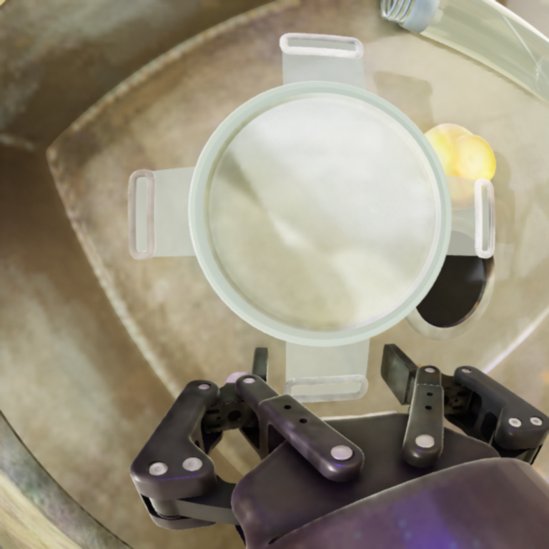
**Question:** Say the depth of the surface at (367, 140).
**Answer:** ~13.8 cm

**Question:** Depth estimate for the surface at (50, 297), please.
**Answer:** ~13.6 cm

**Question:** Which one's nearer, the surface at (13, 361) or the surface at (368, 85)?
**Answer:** the surface at (13, 361)

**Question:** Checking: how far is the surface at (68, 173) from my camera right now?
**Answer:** ~18.7 cm

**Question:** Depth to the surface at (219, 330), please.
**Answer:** ~20.6 cm

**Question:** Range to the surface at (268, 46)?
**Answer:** ~17.4 cm

